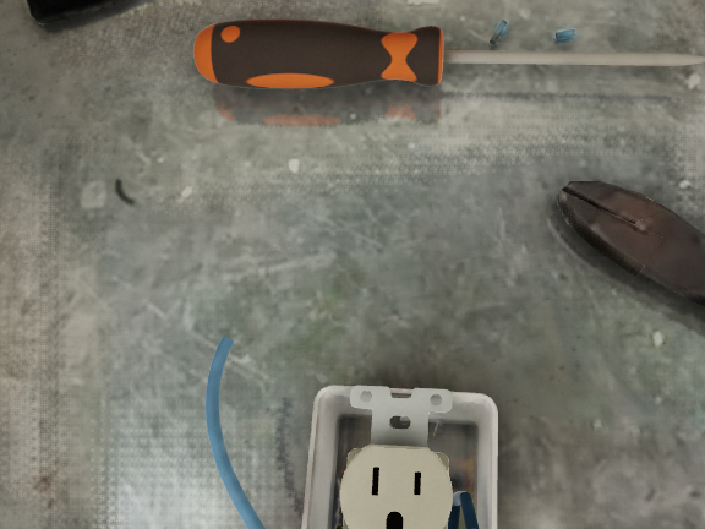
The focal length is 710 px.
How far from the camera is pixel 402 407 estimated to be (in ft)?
0.747

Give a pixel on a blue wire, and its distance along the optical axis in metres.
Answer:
[241,508], 0.208 metres

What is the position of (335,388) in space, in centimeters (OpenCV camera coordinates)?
(-0.5, 4.1, 23.3)

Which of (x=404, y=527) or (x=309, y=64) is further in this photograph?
(x=309, y=64)

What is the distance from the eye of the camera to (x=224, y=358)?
0.746 feet

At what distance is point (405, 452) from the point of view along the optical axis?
216mm

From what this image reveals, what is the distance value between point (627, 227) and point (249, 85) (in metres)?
0.173

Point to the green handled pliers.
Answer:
(633, 222)

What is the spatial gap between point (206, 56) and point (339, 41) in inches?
2.32

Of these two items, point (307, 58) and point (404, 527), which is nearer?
point (404, 527)

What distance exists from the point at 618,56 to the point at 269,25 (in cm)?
15.1

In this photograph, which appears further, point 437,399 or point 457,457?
point 457,457

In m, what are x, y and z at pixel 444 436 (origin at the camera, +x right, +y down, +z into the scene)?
(0.035, 0.065, 0.267)

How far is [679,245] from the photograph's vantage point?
0.890 ft

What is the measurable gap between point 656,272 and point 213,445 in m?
0.175

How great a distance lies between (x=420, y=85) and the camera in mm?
315

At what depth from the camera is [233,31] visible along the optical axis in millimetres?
308

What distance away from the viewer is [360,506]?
8.35 inches

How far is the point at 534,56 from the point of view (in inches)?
12.02
